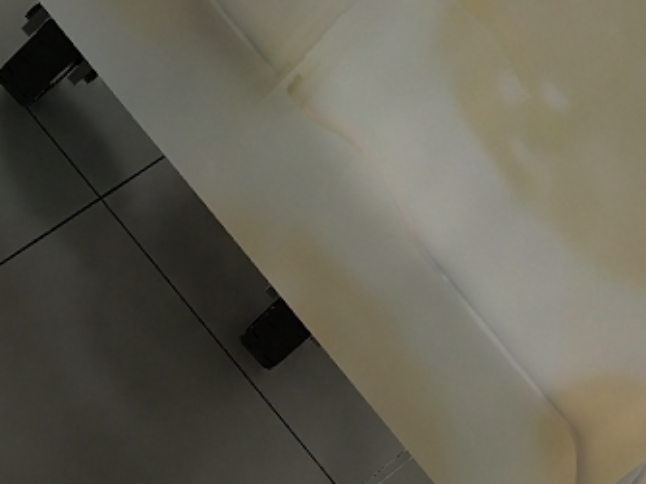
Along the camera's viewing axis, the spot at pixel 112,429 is 3.76 m out.
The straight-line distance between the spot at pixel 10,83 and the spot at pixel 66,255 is 0.18 m.
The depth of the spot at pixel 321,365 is 4.00 m.
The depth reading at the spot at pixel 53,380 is 3.75 m.
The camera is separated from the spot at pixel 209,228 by 4.01 m.
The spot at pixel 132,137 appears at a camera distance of 4.01 m.
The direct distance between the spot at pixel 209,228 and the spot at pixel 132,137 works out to 0.12 m.
